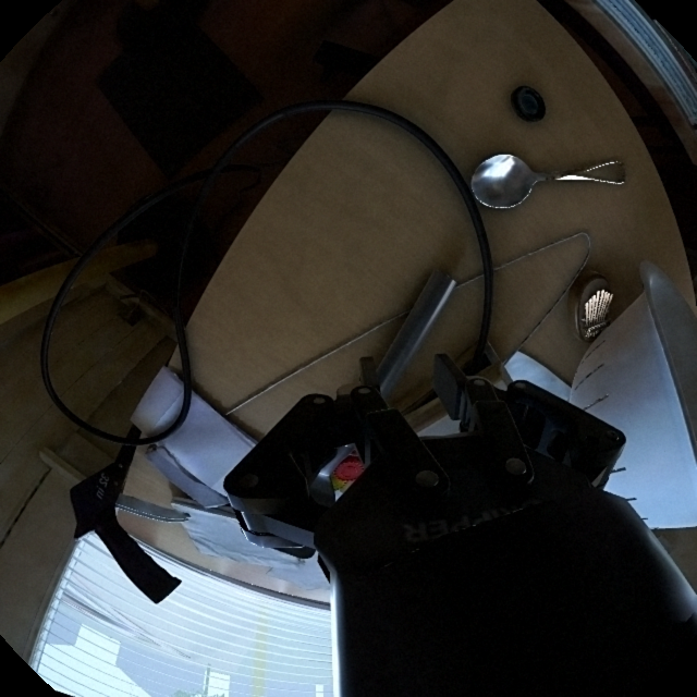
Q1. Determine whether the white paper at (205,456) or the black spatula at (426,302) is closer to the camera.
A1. the black spatula

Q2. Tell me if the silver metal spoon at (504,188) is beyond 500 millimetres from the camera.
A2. no

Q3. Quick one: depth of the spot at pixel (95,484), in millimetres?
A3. about 237 millimetres

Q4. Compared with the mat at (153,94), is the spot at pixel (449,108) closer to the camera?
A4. yes

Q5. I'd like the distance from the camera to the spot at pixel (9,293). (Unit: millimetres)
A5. about 291 millimetres

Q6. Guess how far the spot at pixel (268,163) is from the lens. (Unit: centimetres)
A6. about 78.7 centimetres

